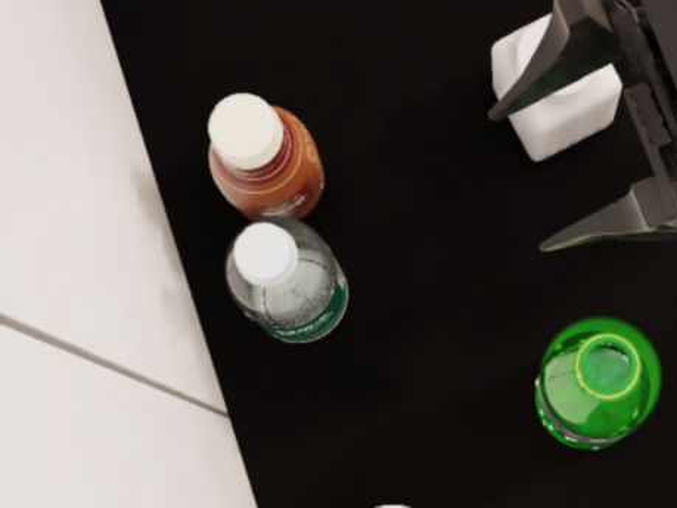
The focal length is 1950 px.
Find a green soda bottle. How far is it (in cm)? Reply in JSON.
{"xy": [617, 377], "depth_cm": 108.9}
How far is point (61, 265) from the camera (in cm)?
77.1
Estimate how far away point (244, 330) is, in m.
1.162
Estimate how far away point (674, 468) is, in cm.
114.5
